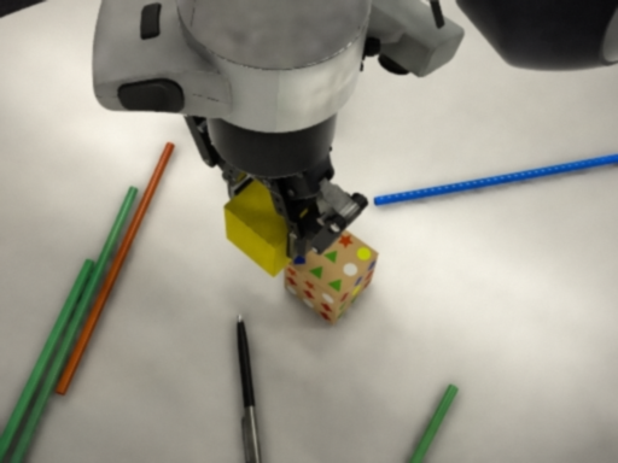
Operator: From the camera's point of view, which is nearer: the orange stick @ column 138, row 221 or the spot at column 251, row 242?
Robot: The spot at column 251, row 242
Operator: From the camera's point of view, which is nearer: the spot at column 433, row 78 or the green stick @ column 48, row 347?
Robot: The green stick @ column 48, row 347
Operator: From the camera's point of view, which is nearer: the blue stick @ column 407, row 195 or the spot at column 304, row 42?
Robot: The spot at column 304, row 42
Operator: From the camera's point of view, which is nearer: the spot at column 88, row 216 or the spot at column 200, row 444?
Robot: The spot at column 200, row 444
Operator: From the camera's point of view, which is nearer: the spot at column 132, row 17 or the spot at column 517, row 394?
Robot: The spot at column 132, row 17
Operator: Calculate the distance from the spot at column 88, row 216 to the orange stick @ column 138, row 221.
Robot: 48 mm
